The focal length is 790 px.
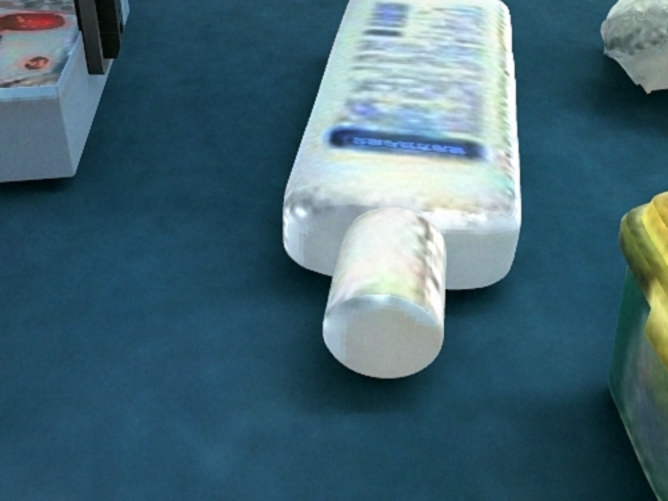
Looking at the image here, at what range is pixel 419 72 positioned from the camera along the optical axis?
28.3 cm

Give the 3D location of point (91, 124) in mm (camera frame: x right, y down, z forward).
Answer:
(-94, -49, 306)

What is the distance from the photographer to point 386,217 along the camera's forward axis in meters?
0.216

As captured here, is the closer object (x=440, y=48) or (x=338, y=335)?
(x=338, y=335)

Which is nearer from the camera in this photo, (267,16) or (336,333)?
(336,333)

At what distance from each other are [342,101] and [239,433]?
0.121 metres

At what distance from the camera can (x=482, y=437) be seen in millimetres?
198

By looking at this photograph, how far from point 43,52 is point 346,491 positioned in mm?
185

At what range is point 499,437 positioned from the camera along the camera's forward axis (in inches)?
7.80

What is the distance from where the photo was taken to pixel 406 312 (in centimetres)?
19.4

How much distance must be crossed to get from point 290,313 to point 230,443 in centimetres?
4.9

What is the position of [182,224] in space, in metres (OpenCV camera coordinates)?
(-0.051, -0.009, 0.266)

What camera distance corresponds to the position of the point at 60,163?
273mm

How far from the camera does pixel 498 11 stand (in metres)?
0.335

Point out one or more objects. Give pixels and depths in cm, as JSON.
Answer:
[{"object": "white lotion bottle", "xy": [402, 109], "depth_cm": 26.0}]

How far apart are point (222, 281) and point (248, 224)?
30 mm

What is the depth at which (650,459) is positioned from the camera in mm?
183
